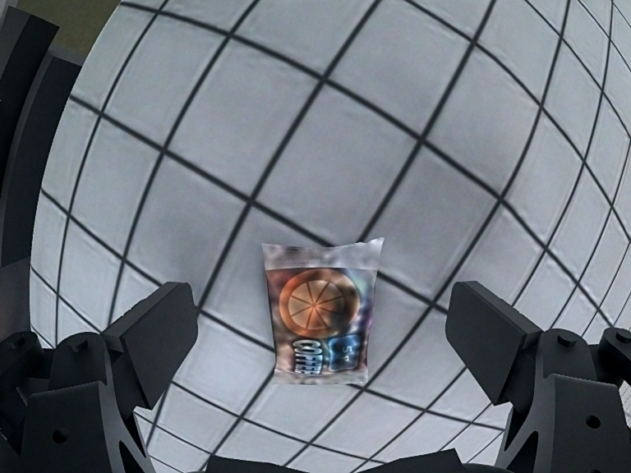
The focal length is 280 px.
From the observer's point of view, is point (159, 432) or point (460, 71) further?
point (159, 432)

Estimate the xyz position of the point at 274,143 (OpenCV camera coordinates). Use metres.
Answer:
(-0.014, -0.030, 0.088)

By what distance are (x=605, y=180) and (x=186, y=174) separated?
194 mm

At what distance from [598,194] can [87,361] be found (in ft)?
0.640

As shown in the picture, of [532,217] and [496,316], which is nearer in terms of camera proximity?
[496,316]

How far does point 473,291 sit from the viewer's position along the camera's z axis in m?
0.072

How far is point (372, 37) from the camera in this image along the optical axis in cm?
7.9

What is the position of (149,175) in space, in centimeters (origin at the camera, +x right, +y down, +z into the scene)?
(-6.1, -2.3, 9.0)

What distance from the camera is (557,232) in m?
0.093

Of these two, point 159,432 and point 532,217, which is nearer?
point 532,217

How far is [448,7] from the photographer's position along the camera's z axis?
7.5 centimetres

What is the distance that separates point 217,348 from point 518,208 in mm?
132

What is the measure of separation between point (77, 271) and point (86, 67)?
0.094m

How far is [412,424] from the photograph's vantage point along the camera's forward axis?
4.51 inches

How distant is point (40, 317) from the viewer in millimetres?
106

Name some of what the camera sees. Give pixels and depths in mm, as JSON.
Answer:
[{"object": "dark brown wrapped candy", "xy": [333, 280], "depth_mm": 92}]

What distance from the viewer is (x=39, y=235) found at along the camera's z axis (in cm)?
9.5

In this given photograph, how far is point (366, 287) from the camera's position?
92mm
